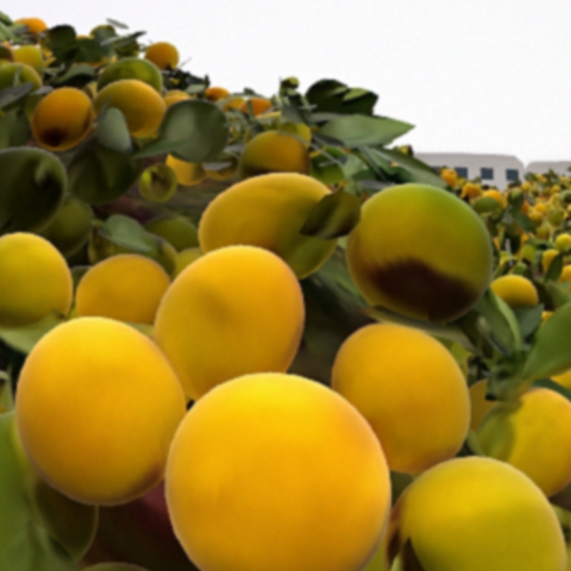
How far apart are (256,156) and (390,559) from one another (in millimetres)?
211

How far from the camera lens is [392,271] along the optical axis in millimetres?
107

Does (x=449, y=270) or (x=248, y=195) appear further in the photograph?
(x=248, y=195)

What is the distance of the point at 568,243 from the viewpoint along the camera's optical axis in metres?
0.493

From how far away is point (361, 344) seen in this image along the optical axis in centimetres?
10.1

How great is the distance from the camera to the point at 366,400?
3.48 inches

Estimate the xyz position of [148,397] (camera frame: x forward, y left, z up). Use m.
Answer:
(0.067, 0.031, -0.024)

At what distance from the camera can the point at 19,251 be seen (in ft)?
0.363

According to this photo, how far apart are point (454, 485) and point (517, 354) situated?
0.268 ft

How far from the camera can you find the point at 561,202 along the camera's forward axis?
635 mm

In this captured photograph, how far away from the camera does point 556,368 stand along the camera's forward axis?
10.4 cm

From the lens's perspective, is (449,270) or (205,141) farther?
(205,141)

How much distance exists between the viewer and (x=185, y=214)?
1.253 ft

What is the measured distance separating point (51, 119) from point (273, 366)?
239 millimetres

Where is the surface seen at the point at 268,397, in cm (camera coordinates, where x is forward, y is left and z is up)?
(6.1, 0.3, -2.1)

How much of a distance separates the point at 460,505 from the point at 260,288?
0.074 m

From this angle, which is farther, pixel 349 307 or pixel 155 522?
pixel 349 307
